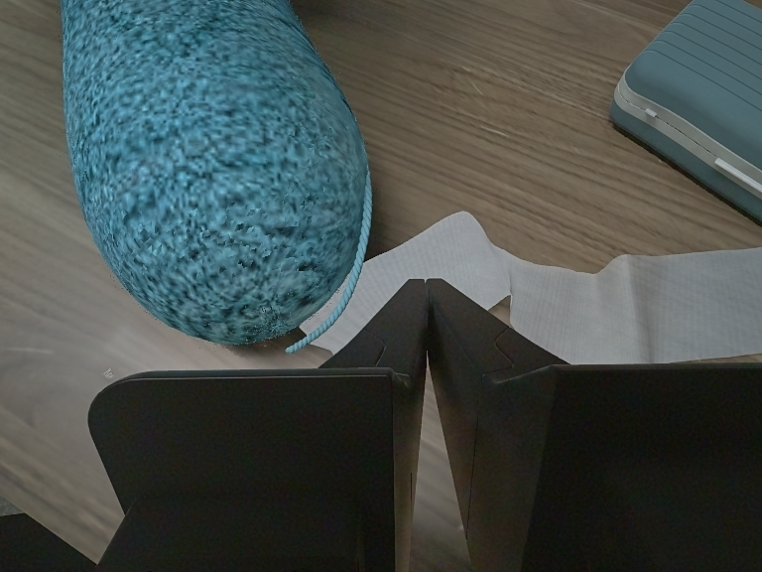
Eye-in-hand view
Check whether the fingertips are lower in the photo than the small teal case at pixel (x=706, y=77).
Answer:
yes
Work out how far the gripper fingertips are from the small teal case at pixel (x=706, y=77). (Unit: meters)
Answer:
0.197
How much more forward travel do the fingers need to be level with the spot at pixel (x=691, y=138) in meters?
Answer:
0.131
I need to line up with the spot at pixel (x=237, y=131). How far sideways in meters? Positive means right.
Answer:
-0.055
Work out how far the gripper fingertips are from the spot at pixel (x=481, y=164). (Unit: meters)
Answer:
0.155
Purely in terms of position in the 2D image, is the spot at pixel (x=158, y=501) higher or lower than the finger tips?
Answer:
lower
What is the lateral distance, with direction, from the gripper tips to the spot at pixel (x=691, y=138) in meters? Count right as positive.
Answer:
0.139
